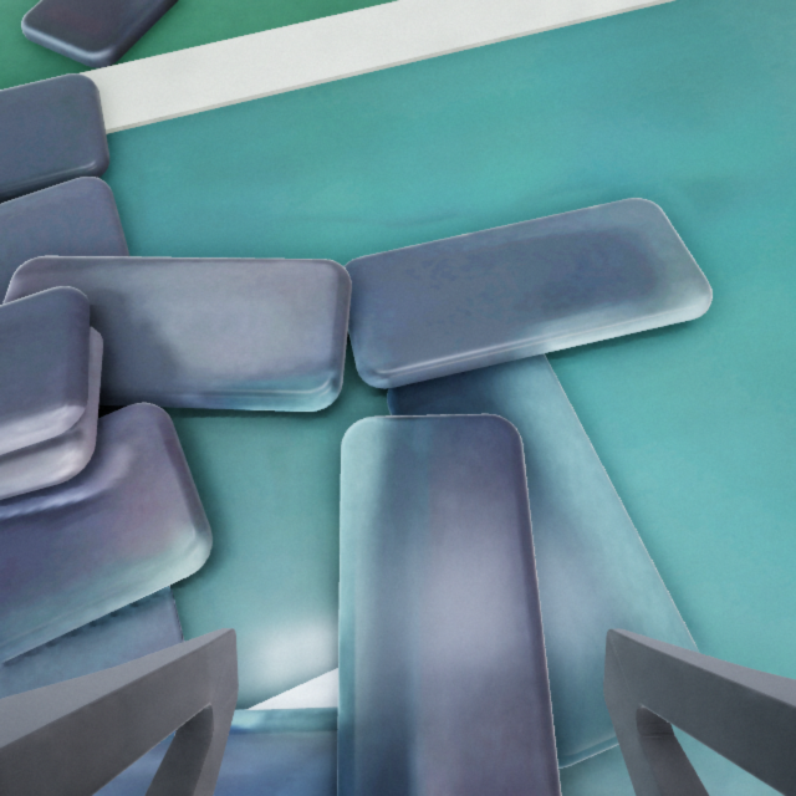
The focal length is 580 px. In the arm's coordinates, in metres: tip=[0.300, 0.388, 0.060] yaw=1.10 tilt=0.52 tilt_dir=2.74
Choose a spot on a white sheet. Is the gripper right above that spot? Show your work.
White sheet: at (320, 697)
Going straight down, the gripper lands at: (421, 651)
Gap right in the picture ≈ -0.028 m
Gap up in the picture ≈ -0.012 m
Picture right, in the arm's axes = (cos(yaw), sin(yaw)) = (cos(1.10), sin(1.10)) = (0.454, 0.891)
Picture up, in the arm's axes = (-sin(yaw), cos(yaw)) = (-0.891, 0.454)
Move = gap right × picture right + gap up × picture up = -0.028 × (0.454, 0.891) + (-0.012) × (-0.891, 0.454) = (-0.002, -0.030) m
Target = tip + move = (0.300, 0.388) + (-0.002, -0.030) = (0.298, 0.358) m
Distance to move = √((-0.002)² + (-0.030)²) = 0.030 m
Lined up (within 0.02 m)? 0.030 ≥ 0.02, so no
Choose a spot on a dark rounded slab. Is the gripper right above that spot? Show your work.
Dark rounded slab: at (414, 603)
Going straight down, the gripper lands at: (421, 651)
Gap right in the picture ≈ -0.001 m
Gap up in the picture ≈ 0.012 m
Picture right, in the arm's axes = (cos(yaw), sin(yaw)) = (cos(1.10), sin(1.10)) = (0.454, 0.891)
Picture up, in the arm's axes = (-sin(yaw), cos(yaw)) = (-0.891, 0.454)
Move = gap right × picture right + gap up × picture up = -0.001 × (0.454, 0.891) + 0.012 × (-0.891, 0.454) = (-0.011, 0.005) m
Target = tip + move = (0.300, 0.388) + (-0.011, 0.005) = (0.289, 0.393) m
Distance to move = √((-0.011)² + 0.005²) = 0.012 m
Lined up (within 0.02 m)? 0.012 < 0.02, so yes
